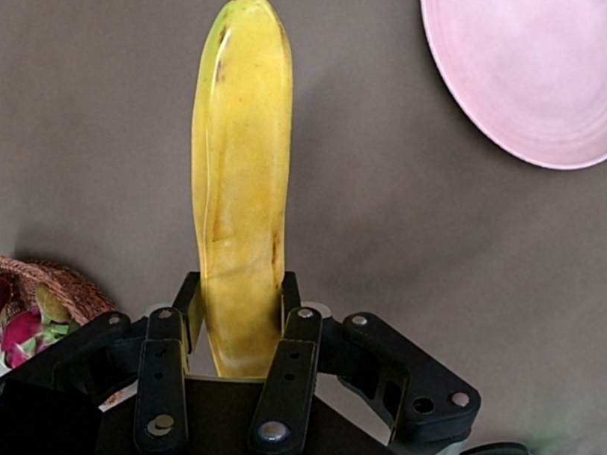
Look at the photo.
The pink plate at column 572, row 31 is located 288 millimeters from the end effector's fingertips.
